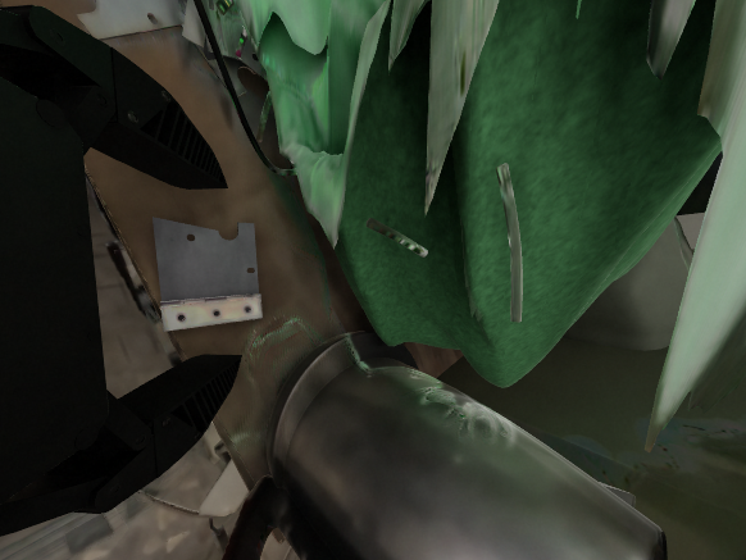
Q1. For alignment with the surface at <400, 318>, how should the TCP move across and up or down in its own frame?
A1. Right by 10.8 cm / down by 3.1 cm.

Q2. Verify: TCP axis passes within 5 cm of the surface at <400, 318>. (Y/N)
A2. N.

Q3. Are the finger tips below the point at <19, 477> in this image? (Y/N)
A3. N.

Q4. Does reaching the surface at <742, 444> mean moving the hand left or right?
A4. Right.

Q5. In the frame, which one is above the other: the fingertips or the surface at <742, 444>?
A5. The fingertips.

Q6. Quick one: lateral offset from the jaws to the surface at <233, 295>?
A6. Left by 0.7 cm.

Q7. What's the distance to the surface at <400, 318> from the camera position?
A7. 18.5 cm.

